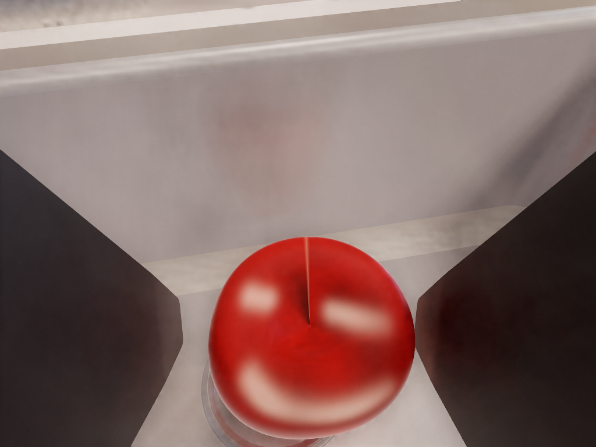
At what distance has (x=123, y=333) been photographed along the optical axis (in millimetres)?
65

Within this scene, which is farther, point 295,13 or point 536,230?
point 295,13

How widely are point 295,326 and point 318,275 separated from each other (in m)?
0.012

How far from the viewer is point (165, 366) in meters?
0.083

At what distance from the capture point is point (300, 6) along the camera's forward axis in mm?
110

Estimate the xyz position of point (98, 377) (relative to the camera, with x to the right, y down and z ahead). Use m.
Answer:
(-0.028, 0.022, 0.058)

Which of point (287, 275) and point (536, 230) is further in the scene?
point (287, 275)

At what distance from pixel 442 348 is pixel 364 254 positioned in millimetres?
27

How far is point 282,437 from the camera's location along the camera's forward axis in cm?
8.2

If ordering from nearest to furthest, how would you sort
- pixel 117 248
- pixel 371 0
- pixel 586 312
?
pixel 586 312, pixel 117 248, pixel 371 0

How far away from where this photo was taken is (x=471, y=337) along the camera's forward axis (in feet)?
0.216

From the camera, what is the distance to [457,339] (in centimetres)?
7.1

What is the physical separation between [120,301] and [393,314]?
53 mm

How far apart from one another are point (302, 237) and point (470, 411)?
50 mm

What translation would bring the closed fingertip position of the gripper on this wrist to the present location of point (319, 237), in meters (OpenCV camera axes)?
(0.005, -0.018, 0.004)

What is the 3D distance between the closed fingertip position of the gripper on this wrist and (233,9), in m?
0.082

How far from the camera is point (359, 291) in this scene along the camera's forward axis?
9.0cm

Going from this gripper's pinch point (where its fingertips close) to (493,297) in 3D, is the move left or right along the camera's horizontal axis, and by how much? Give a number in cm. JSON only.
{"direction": "right", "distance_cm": 2.8}

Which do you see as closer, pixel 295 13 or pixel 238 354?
pixel 238 354

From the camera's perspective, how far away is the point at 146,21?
107mm

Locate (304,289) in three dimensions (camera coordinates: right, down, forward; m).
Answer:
(0.001, 0.015, 0.093)

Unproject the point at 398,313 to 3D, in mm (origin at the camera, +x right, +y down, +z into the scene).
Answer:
(21, 19, 87)

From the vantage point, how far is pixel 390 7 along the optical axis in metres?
0.109

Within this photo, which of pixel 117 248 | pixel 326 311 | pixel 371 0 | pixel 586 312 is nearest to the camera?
pixel 586 312

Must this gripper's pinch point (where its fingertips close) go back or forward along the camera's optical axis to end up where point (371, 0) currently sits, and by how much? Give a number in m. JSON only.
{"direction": "forward", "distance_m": 0.017}
